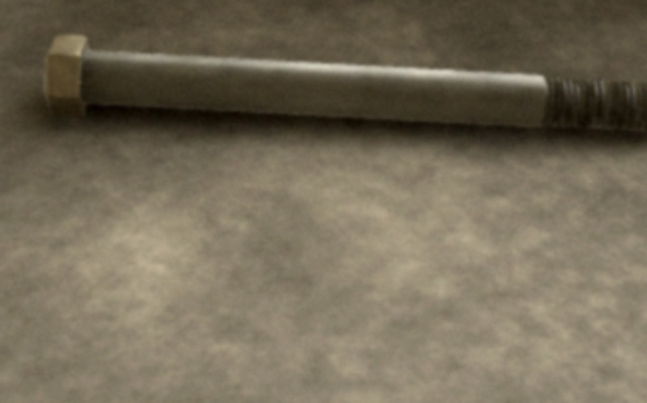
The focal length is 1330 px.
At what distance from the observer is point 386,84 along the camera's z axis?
20.21 inches

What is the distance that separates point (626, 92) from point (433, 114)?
3.01 inches

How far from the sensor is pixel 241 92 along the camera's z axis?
0.513 m

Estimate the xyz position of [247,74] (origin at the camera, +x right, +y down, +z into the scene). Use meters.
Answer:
(-0.029, -0.049, 0.513)

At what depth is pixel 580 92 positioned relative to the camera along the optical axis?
0.516 metres

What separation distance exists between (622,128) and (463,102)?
0.214 feet

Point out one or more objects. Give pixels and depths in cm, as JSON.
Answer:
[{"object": "long grey metal rod", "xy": [576, 104], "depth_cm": 51.4}]

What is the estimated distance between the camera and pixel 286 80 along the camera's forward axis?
512 millimetres

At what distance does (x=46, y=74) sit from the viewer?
509mm

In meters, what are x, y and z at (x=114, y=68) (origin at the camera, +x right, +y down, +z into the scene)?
(-0.080, -0.051, 0.512)

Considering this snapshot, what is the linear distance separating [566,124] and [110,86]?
0.585ft

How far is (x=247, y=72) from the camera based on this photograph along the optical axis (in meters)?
0.513

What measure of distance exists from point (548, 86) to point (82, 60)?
18.1 centimetres

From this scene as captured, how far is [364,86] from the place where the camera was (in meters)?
0.513

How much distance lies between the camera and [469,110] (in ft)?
1.690
